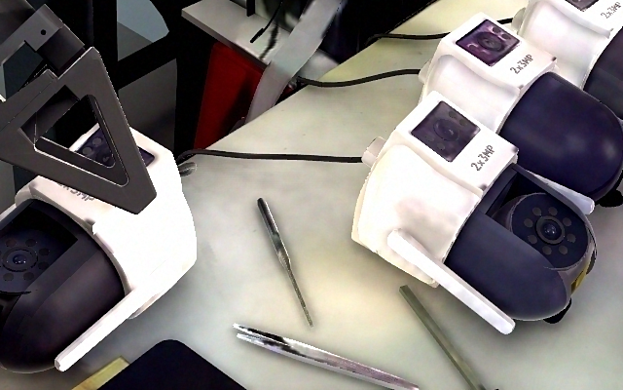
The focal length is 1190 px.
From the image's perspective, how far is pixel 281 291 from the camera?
100.9cm

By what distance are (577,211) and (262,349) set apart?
28.0 cm

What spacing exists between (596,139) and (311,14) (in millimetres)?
724

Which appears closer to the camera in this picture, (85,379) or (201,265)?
(85,379)

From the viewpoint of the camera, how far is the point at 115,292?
895 mm

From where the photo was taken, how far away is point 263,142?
1158 millimetres

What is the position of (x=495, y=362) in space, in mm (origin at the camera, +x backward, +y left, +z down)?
(-971, -150, 136)

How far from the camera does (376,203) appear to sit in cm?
96.9

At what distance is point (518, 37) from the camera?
110.2cm

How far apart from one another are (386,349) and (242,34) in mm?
885

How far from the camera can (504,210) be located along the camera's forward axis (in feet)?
3.216

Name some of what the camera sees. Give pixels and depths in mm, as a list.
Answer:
- metal tweezers (308, 354): 949 mm
- black cable (246, 156): 1101 mm
- screwdriver (261, 203): 1078 mm

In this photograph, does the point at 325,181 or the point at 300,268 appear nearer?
the point at 300,268

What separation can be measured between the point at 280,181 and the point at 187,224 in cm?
21.0

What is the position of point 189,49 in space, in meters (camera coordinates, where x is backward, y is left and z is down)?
(-1.910, 0.196, -0.233)

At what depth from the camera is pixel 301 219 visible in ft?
3.540

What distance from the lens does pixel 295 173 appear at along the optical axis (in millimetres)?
1128

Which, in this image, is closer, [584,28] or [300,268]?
[300,268]
